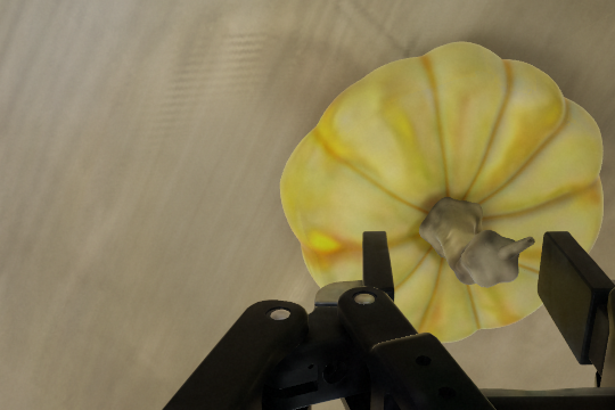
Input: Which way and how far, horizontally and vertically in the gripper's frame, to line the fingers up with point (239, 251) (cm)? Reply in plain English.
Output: Aligning the claw with point (239, 251) in gripper coordinates takes 9.0 centimeters left and 4.9 centimeters down.
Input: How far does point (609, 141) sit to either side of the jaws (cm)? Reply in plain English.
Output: Laterally, point (609, 141) lies away from the gripper tips by 8.9 centimeters right.
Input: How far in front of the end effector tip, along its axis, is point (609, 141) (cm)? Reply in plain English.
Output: The forward distance from the fingertips along the approach axis to point (609, 141) is 10.6 centimeters.
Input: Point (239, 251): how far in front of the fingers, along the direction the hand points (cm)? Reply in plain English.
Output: The gripper's remaining advance to be level with point (239, 251) is 10.4 centimeters.
